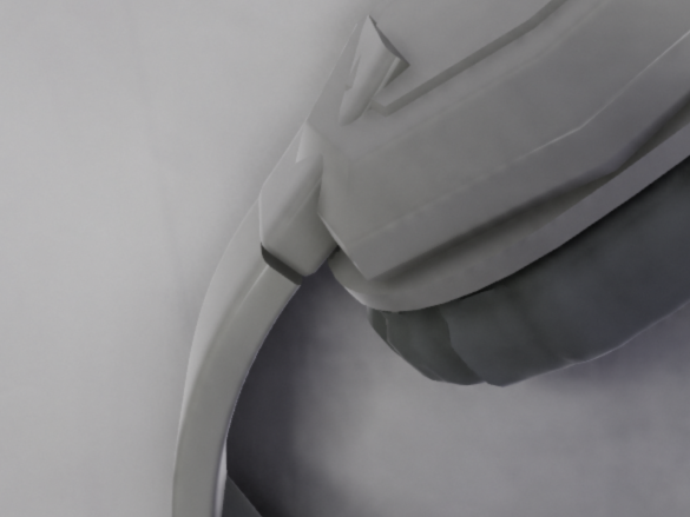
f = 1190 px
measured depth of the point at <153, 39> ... 235 mm
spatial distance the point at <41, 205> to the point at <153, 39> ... 41 mm
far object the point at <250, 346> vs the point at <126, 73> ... The point at <126, 73>
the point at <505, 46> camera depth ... 167 mm
